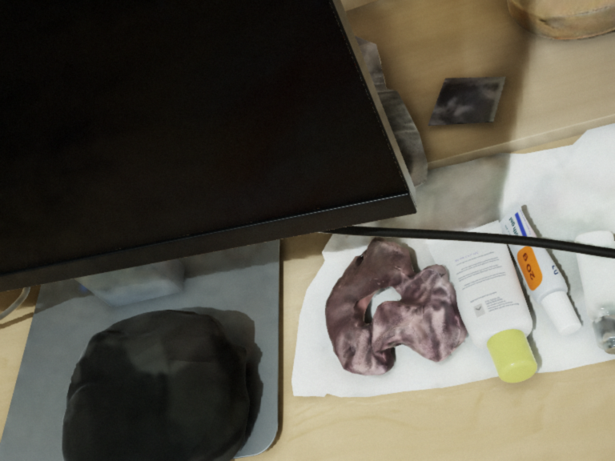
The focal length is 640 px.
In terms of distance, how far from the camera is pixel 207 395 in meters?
0.414

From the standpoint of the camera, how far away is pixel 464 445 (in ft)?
1.306

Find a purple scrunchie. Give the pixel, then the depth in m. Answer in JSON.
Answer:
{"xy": [404, 320], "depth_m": 0.426}

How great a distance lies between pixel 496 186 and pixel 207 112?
0.968ft

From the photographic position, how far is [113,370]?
446 millimetres

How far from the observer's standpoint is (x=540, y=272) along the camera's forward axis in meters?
0.418

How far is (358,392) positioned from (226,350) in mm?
96

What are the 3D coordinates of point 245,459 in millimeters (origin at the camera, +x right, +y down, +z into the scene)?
(-43, 159, 447)

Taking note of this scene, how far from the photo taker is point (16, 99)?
260 millimetres

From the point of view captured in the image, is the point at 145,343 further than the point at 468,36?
No

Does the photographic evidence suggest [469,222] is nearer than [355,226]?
No

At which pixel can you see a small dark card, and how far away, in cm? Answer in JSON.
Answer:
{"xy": [460, 96], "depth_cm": 53.8}

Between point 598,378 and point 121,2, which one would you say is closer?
point 121,2

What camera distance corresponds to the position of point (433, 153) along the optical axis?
518 millimetres

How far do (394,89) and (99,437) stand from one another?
372mm

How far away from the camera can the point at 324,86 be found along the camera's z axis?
248mm

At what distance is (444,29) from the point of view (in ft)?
1.960

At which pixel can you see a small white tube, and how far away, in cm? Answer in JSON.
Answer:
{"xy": [528, 259], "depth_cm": 43.0}

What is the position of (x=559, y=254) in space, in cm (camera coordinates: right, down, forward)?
(17.3, 1.7, 44.1)

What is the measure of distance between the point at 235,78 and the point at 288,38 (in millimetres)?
28
